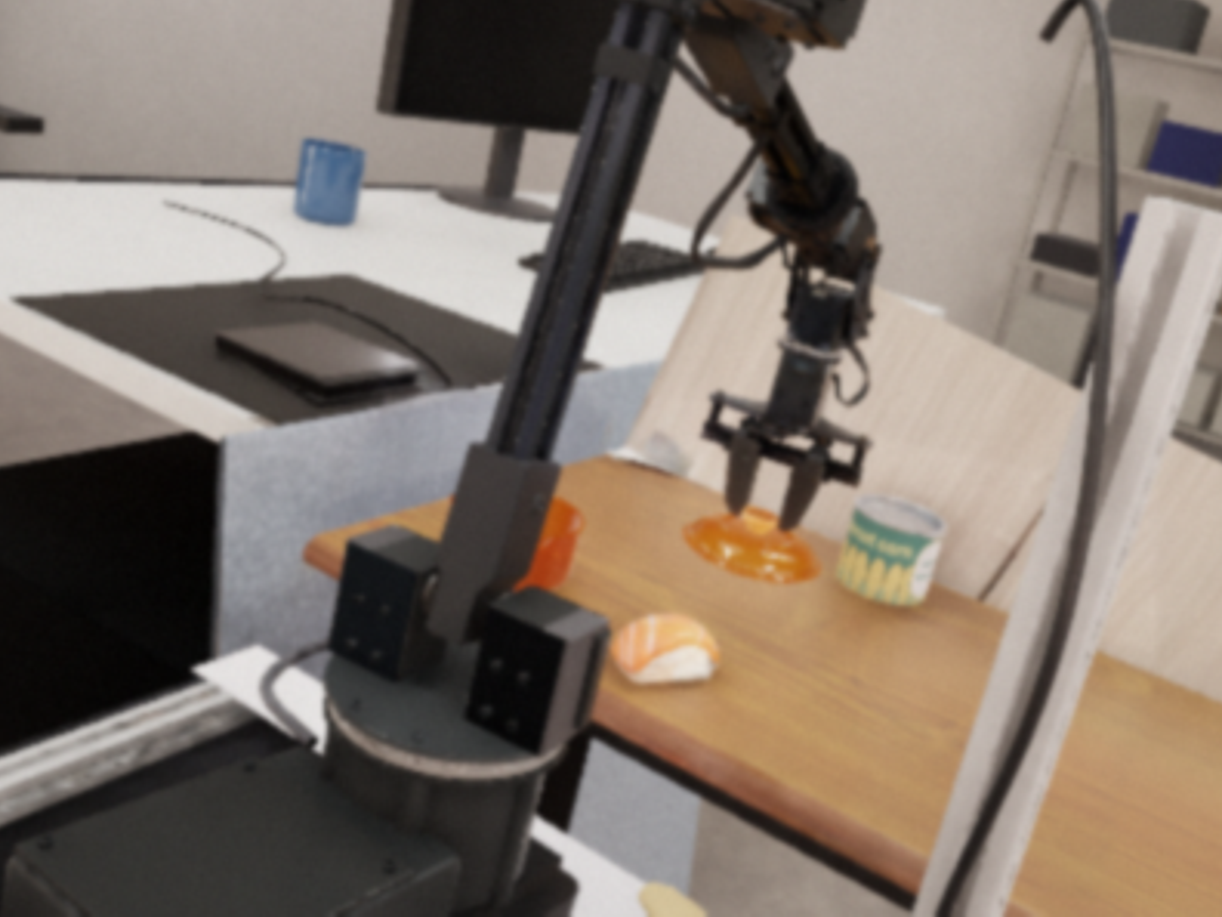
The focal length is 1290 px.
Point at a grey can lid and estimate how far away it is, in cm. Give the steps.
Location: (914, 514)
Endpoints: (855, 499), (947, 530)
Apparent size = sqrt((947 - 855)**2 + (530 - 499)**2) = 97 px
Real size ~ 6.9 cm
Depth = focal length * real size / apparent size = 1290 * 6.9 / 97 = 91.8 cm
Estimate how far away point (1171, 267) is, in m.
0.300
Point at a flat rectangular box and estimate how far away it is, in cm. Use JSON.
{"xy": [344, 372], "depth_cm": 101.1}
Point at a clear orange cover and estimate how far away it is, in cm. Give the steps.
Location: (782, 554)
Endpoints: (685, 526), (820, 559)
Apparent size = sqrt((820 - 685)**2 + (559 - 526)**2) = 139 px
Real size ~ 8.6 cm
Depth = focal length * real size / apparent size = 1290 * 8.6 / 139 = 79.8 cm
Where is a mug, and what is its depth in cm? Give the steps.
Location: (334, 180)
Endpoints: (296, 178), (360, 188)
Apparent size = sqrt((360 - 296)**2 + (188 - 178)**2) = 65 px
Real size ~ 7.8 cm
Depth = focal length * real size / apparent size = 1290 * 7.8 / 65 = 154.8 cm
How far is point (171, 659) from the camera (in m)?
1.089
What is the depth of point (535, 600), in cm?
48.2
